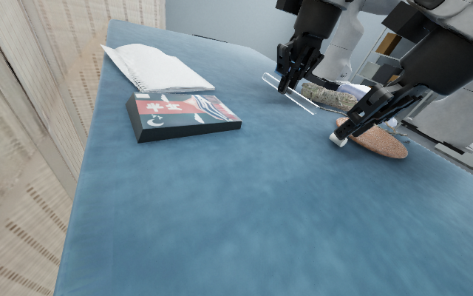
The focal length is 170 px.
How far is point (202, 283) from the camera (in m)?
0.121
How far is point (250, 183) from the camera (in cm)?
20.3
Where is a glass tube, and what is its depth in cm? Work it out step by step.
Position in the image: (295, 97)
Endpoints: (286, 91), (317, 111)
Size in the image = sqrt((317 - 286)^2 + (111 - 91)^2) = 37 px
Real size: about 8.8 cm
Depth = focal length * real size / size in the image = 170 * 8.8 / 37 = 40.4 cm
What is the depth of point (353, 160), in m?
0.304
